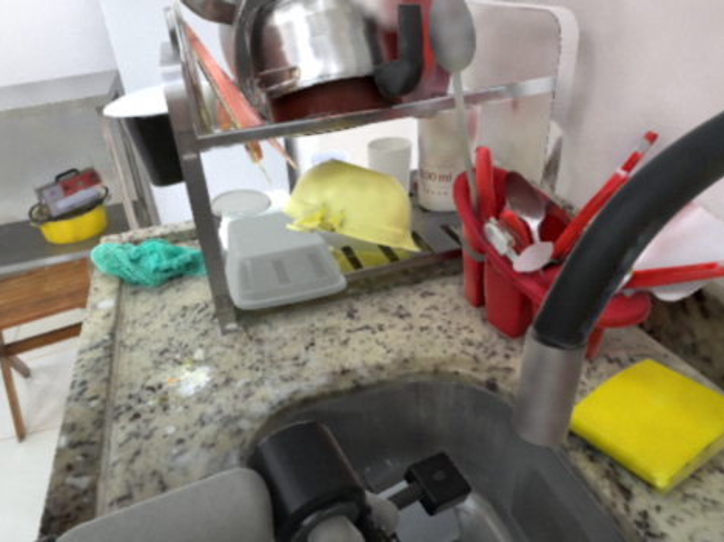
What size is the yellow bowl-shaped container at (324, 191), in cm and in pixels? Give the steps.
True size: about 15.2 cm
Edges: (292, 191), (412, 211)
Size in the image = sqrt((412 - 292)^2 + (211 - 191)^2) = 122 px
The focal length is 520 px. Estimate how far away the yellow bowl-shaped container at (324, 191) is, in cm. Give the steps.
Depth = focal length * true size / size in the image = 520 * 15.2 / 122 = 64.8 cm
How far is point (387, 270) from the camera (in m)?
0.622
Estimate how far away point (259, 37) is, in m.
0.531
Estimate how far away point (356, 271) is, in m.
0.613
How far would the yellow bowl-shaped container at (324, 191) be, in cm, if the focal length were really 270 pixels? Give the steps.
Depth = focal length * true size / size in the image = 270 * 15.2 / 122 = 33.6 cm
